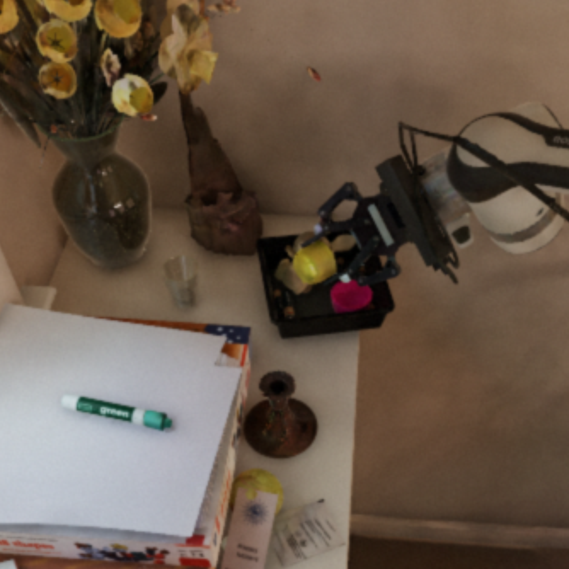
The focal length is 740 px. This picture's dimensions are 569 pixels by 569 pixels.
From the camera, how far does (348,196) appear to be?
3.264 feet

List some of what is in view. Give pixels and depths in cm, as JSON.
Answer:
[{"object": "brown rustic decoration", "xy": [217, 198], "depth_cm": 109.0}, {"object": "small flat packet", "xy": [310, 535], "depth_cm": 81.1}, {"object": "papers", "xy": [118, 479], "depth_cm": 73.9}]

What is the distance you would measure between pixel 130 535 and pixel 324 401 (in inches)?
13.11

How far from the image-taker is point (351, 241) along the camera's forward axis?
1.10 meters

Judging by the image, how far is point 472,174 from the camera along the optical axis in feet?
2.60

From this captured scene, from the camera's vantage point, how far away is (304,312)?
1.07m

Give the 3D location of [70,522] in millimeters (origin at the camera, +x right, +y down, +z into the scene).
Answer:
(-209, 235, 708)

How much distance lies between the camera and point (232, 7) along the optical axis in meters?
0.75

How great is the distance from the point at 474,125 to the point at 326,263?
0.946 ft

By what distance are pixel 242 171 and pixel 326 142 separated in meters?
0.14

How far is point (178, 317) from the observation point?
1068mm

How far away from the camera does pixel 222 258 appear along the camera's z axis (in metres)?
1.16

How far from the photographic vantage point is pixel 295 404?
3.094ft

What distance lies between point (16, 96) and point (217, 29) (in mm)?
268

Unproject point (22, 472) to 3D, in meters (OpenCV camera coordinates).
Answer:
(-0.267, 0.195, 0.751)
